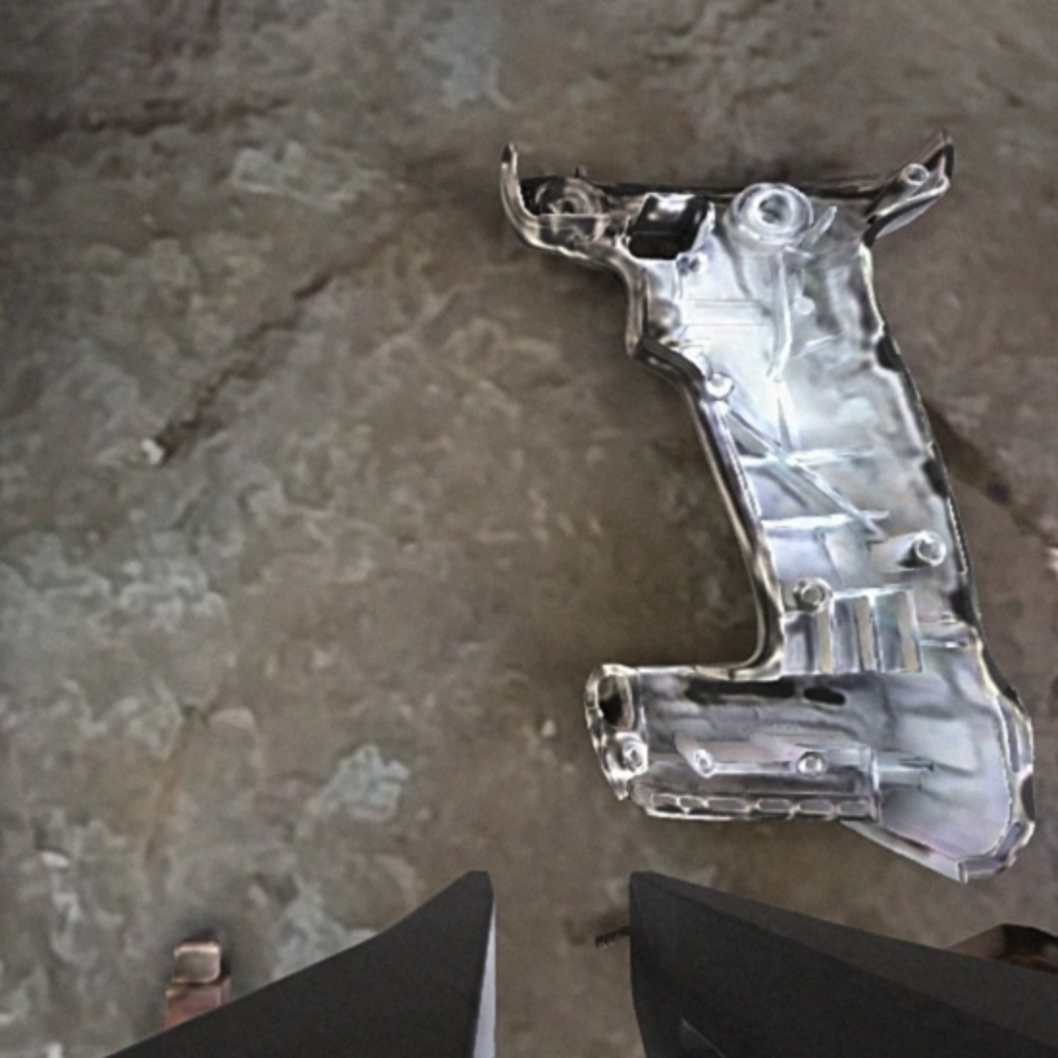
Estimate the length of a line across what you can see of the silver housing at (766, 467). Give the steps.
Physical size ≈ 14.1 cm
Endpoints: (729, 186), (814, 820)
Apparent size = √((814 - 729)² + (820 - 186)²) = 640 px
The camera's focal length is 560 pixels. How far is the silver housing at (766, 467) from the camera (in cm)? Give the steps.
Distance = focal length × physical size / apparent size = 560 × 14.1 / 640 = 12.3 cm
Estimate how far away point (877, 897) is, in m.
0.13
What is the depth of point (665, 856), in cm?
12.7
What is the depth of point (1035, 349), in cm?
13.8
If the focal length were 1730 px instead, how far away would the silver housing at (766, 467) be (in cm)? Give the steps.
Distance = focal length × physical size / apparent size = 1730 × 14.1 / 640 = 38.1 cm
